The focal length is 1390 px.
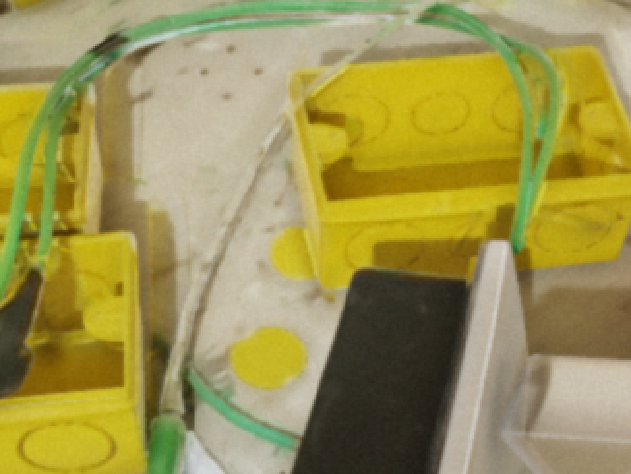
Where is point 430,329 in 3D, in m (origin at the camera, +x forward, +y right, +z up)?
(0.364, 0.030, -0.024)

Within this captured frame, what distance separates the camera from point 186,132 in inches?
19.36

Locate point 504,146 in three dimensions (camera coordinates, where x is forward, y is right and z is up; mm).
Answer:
(483, 66, 32)

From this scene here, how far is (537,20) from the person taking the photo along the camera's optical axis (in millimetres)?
526

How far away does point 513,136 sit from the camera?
480 millimetres

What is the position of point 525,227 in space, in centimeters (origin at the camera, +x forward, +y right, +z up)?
(39.8, 6.0, 0.3)

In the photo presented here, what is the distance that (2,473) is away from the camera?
15.61 inches

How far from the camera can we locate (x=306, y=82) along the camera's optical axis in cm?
44.5

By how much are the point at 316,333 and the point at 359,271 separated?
0.058 m

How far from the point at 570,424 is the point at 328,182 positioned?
15.4cm

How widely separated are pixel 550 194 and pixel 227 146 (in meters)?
0.125

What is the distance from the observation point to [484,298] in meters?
0.351

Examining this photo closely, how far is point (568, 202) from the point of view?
0.423 m

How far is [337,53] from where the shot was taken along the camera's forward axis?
20.29 inches

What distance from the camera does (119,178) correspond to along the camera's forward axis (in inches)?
18.85

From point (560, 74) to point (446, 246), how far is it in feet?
0.242
